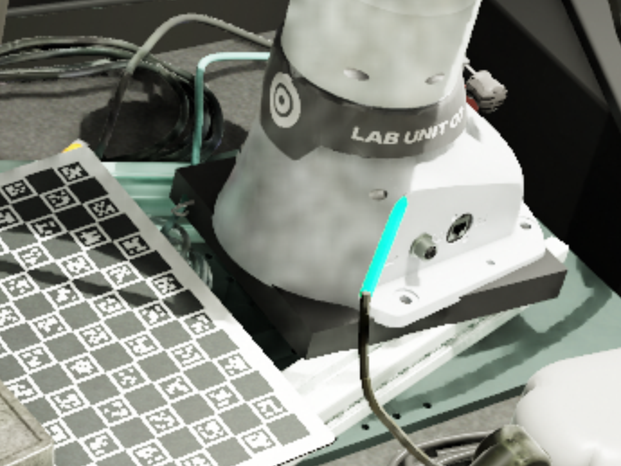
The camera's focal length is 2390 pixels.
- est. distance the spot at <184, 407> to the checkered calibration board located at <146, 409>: 0.02 m
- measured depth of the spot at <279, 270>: 1.48 m
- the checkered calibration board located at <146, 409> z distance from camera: 1.38 m
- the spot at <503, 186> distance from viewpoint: 1.52 m
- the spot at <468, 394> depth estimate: 1.53 m
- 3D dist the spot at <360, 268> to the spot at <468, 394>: 0.13 m
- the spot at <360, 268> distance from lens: 1.46 m
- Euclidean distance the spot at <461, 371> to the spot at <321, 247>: 0.15 m
